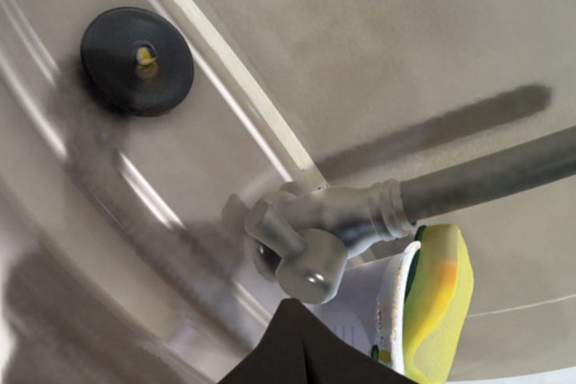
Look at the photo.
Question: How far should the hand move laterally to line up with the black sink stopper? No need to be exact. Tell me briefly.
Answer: 0.07m left, approximately.

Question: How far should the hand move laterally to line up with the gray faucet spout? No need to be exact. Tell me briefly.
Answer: 0.07m right, approximately.

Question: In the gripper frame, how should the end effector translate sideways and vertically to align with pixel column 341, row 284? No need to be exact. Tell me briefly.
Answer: It's 0.04m right and 0.04m down.

